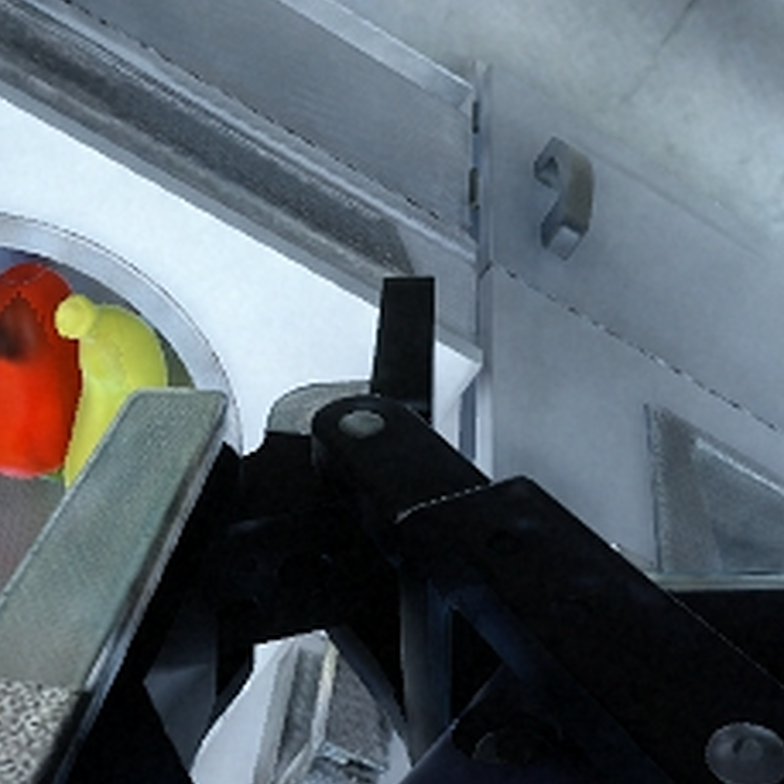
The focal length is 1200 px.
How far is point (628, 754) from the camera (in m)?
0.080
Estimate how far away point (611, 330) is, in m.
0.489
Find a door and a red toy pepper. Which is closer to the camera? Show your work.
Door: at (275, 56), depth ≈ 54.6 cm
Red toy pepper: at (18, 388), depth ≈ 41.9 cm
Comparison: 41.9 < 54.6
Answer: red toy pepper
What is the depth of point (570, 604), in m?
0.091
